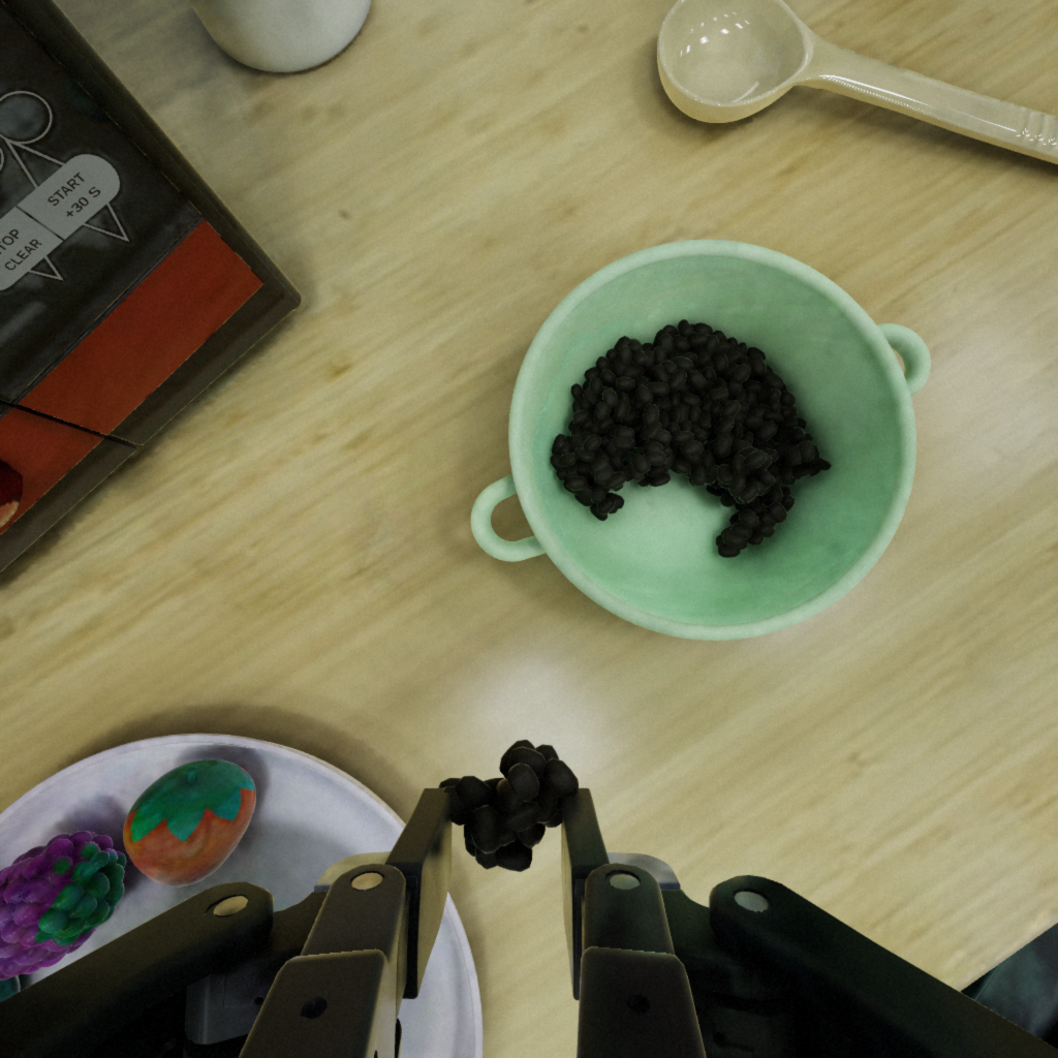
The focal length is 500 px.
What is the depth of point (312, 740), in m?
0.24
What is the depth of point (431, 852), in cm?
9.6
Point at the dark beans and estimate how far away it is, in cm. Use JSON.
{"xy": [690, 430], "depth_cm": 23.2}
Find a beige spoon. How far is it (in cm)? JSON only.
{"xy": [718, 79], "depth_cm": 25.6}
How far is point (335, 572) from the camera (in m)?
0.24
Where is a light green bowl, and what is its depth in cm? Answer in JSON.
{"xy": [837, 356], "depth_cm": 21.2}
